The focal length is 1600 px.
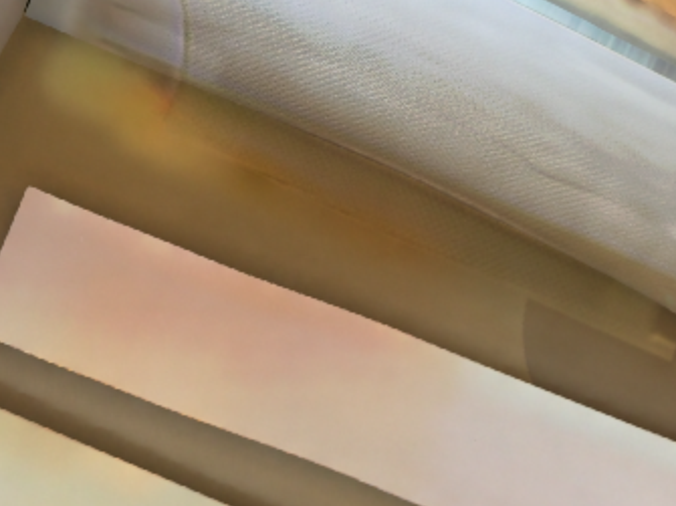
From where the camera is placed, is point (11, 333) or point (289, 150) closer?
point (11, 333)

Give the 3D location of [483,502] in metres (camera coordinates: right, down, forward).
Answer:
(0.047, 0.081, 0.518)

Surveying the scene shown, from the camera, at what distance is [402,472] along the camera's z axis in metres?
0.514

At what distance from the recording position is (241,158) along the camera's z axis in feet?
1.733

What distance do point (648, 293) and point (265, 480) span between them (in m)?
0.145

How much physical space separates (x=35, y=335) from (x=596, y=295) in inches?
7.40

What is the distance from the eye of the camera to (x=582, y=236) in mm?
531

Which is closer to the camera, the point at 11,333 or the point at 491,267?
the point at 11,333

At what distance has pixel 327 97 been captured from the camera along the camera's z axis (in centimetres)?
51.1

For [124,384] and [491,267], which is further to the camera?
[491,267]

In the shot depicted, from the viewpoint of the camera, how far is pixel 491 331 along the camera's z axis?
0.537m

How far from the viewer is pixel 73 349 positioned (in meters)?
0.501

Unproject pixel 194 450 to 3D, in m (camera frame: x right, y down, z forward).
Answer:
(-0.046, 0.064, 0.517)

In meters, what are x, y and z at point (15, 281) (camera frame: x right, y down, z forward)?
(-0.101, 0.009, 0.500)

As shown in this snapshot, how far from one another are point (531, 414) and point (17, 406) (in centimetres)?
16.6

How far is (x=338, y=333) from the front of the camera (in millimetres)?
515

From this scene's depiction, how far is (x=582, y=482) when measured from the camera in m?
0.524

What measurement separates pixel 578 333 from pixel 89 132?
0.176 metres

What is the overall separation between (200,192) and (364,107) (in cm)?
6.1

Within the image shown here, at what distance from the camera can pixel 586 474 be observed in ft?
1.721

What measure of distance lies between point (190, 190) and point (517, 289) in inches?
4.51
